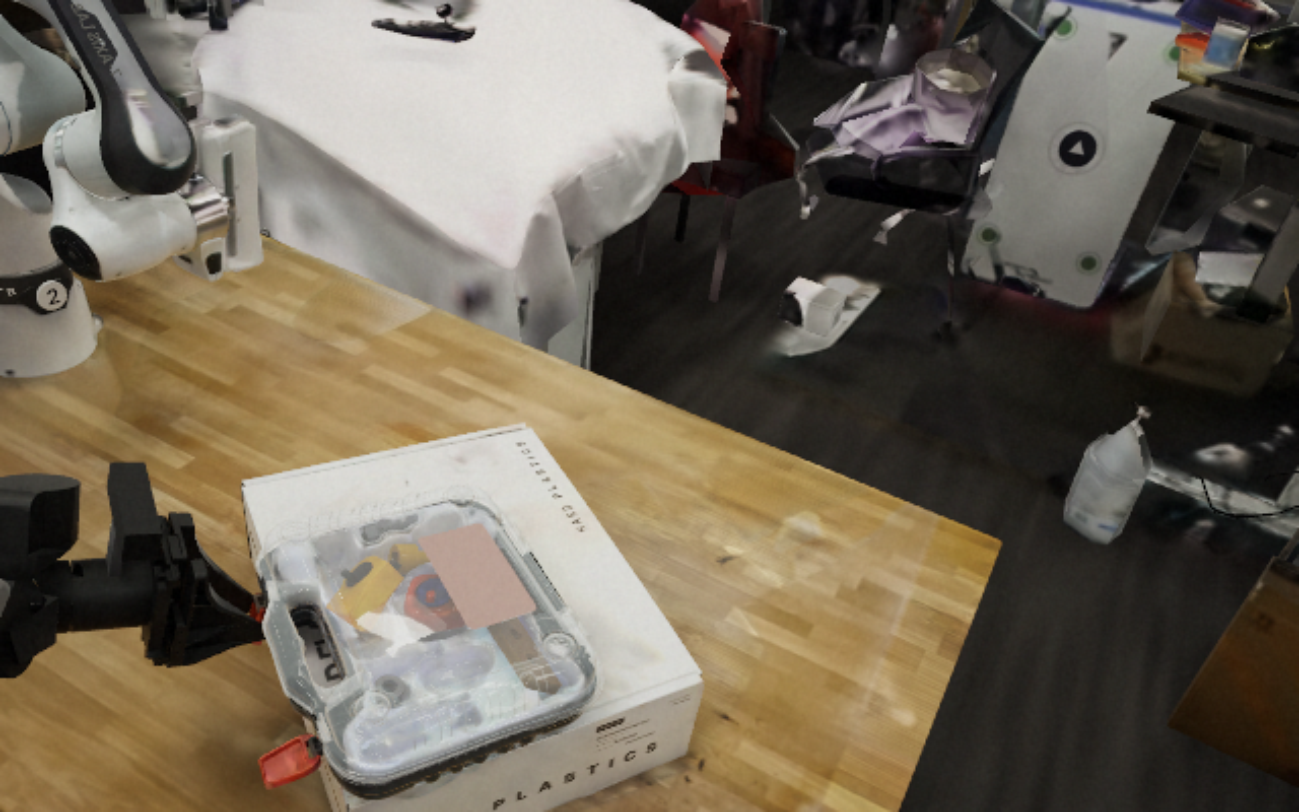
Let me know whether the clear tool case at (419,636) exceeds 100 mm in width.
A: Yes
B: No

A: Yes

what depth is the clear tool case at (419,636) at
A: 1752 mm
B: 841 mm

B: 841 mm

